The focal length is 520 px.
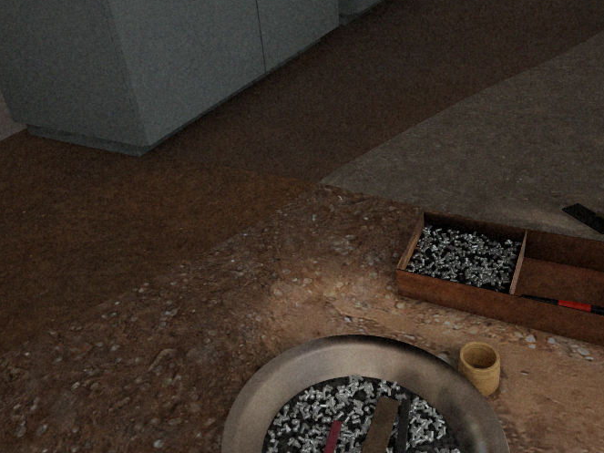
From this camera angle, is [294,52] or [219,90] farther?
[294,52]

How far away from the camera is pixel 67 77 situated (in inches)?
41.21

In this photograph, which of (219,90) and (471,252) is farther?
(219,90)

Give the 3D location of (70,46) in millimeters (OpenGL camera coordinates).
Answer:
(-450, 349, -993)

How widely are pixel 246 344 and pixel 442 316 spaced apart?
24.3 centimetres

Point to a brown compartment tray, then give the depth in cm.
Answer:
(547, 262), 67.0 cm

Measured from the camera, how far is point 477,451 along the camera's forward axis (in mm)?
479

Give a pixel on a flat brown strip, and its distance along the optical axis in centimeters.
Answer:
[374, 450], 48.4 centimeters

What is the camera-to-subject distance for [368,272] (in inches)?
28.43

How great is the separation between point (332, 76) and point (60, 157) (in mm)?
715

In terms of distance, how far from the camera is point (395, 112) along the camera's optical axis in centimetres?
111.3

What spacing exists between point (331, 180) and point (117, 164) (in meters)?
0.479

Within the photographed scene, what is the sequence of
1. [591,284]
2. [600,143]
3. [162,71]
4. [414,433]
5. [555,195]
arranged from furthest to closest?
[162,71] → [600,143] → [555,195] → [591,284] → [414,433]

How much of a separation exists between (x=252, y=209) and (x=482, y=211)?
0.368 m

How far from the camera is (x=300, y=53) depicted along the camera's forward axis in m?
1.602

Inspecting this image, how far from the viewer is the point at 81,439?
52.9 cm

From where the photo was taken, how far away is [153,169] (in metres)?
1.050

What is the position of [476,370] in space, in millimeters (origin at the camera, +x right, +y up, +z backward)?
(174, -144, -524)

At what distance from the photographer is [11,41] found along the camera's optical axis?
1074 mm
